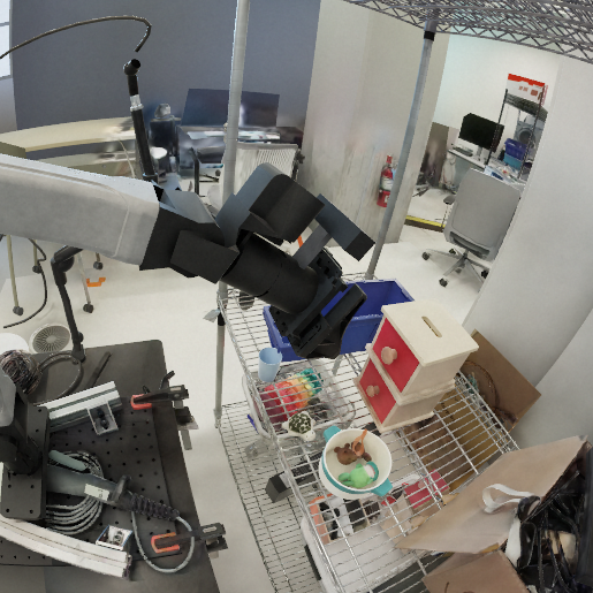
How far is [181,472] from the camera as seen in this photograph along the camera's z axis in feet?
1.629

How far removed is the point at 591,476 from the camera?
1.154ft

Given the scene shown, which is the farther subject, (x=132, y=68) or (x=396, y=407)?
(x=396, y=407)

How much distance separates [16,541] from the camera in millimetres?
280

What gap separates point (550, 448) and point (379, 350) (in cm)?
42.4

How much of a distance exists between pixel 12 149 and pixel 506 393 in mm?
2637

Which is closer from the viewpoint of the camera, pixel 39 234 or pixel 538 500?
pixel 39 234

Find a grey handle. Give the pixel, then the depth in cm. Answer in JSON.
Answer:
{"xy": [75, 487], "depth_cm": 38.7}

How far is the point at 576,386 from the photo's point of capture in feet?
3.278

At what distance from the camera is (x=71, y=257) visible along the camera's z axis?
0.548m

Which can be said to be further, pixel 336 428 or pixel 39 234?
pixel 336 428

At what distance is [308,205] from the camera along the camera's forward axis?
29.8 centimetres

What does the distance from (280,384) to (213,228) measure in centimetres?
97.9

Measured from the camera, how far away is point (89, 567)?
29.7 cm

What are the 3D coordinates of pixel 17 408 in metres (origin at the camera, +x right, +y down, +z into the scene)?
(-0.342, 0.145, 0.315)

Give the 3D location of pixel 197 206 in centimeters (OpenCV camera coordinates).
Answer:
(-8.3, -7.7, 27.9)

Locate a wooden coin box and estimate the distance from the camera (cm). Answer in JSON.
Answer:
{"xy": [422, 335], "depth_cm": 59.1}

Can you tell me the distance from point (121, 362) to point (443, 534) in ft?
2.245

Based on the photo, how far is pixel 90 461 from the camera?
446 mm
